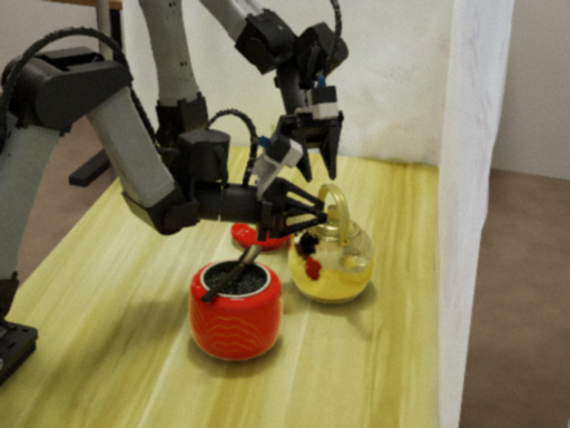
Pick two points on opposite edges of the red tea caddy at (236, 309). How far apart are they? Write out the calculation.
Real span ≈ 12.6 cm
Edge pixels: (188, 309), (282, 309)
Apparent span = 282 − 188 = 94 px
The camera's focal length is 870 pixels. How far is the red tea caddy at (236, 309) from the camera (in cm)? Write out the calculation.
Depth = focal length × real span ÷ apparent span = 870 × 12.6 ÷ 94 = 116.6 cm
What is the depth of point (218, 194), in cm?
122.1
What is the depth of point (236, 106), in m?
1.745
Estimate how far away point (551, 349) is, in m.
2.420
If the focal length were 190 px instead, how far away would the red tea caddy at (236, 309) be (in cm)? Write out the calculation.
Depth = focal length × real span ÷ apparent span = 190 × 12.6 ÷ 94 = 25.5 cm
